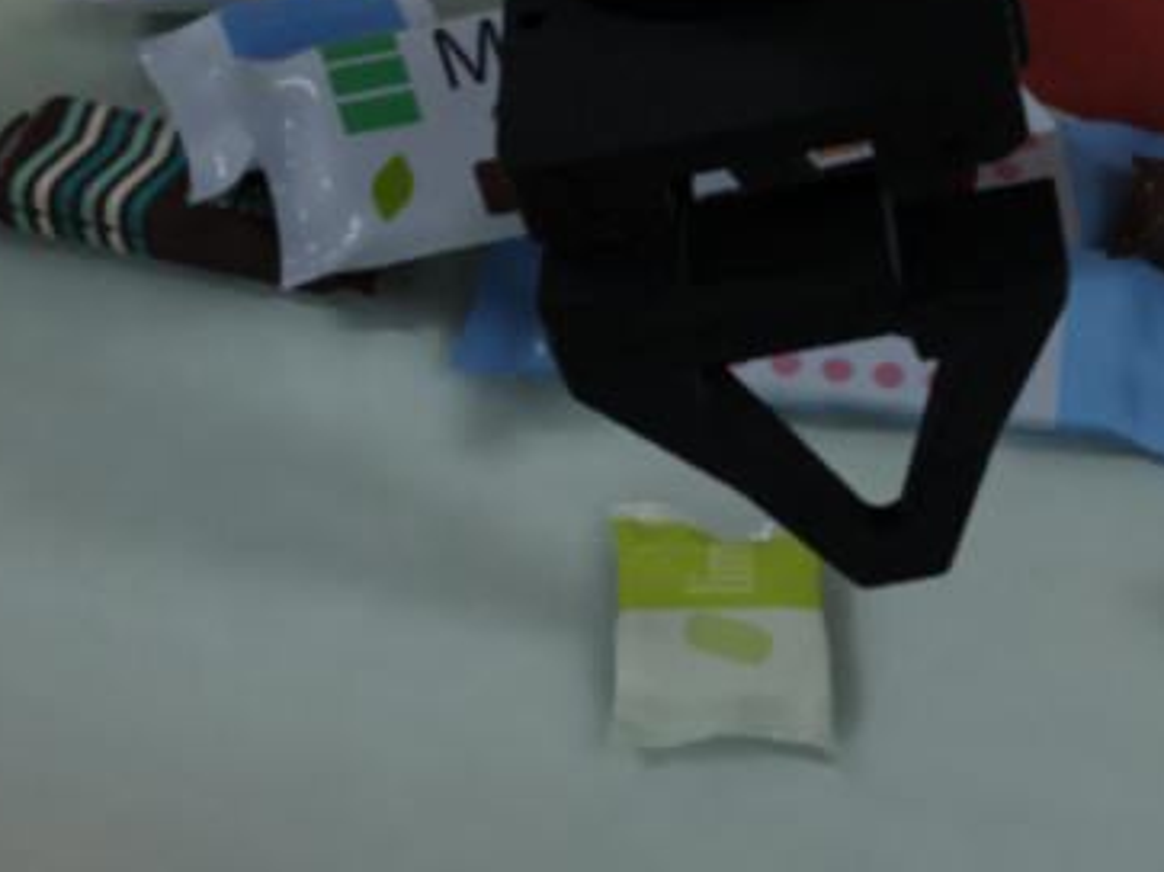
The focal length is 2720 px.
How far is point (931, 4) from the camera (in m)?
0.339
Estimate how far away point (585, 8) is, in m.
0.353
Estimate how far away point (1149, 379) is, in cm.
52.2
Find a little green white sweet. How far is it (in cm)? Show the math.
Location: (723, 594)
Endpoints: (616, 631), (827, 631)
Apparent size = 827 - 616 = 211 px
Physical size ≈ 3.6 cm
Depth = focal length × physical size / apparent size = 2720 × 3.6 / 211 = 46.4 cm
